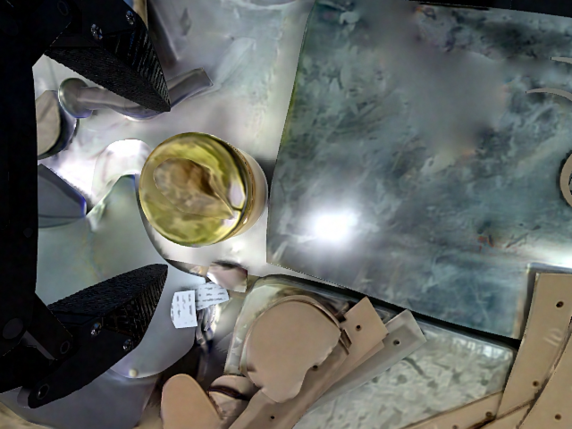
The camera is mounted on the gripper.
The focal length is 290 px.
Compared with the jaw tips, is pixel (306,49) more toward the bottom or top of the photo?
top

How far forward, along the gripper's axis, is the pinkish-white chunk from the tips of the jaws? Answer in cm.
9 cm

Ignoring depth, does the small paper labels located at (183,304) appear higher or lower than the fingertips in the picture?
lower

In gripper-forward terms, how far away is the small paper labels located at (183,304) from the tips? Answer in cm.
8 cm

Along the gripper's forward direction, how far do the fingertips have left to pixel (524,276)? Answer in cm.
6 cm

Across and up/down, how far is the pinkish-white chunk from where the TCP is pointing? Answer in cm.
0 cm right; 8 cm down

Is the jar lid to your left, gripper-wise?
no

